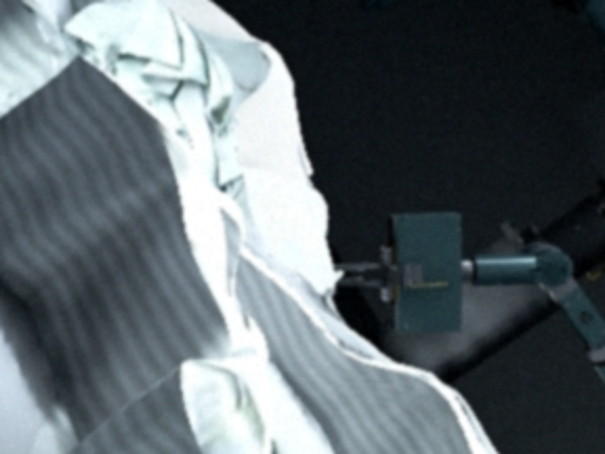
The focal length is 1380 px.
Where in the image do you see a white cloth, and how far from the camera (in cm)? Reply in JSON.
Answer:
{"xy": [263, 156], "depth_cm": 168.9}

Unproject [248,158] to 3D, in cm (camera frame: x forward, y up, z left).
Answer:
(167.1, 8.2, 6.5)

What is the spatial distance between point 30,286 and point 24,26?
24.3cm

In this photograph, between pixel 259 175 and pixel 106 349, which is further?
pixel 259 175

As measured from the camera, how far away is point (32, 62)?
127.5 cm

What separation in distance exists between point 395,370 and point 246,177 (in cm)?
31.6

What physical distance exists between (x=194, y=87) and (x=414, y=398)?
1.763 feet

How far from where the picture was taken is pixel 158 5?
1.761 m

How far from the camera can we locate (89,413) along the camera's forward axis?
1.139 meters

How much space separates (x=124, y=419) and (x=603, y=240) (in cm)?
139.4

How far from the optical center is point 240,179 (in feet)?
6.025

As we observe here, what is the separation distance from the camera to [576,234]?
7.285 feet

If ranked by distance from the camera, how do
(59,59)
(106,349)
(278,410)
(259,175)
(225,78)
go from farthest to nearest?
(225,78) → (259,175) → (278,410) → (59,59) → (106,349)

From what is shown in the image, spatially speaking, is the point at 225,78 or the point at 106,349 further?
the point at 225,78

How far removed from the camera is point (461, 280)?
178.4 centimetres

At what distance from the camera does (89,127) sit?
1.200 meters

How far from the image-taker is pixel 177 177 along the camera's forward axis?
1183 millimetres

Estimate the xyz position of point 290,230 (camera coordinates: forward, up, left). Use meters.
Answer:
(1.681, -0.004, 0.014)
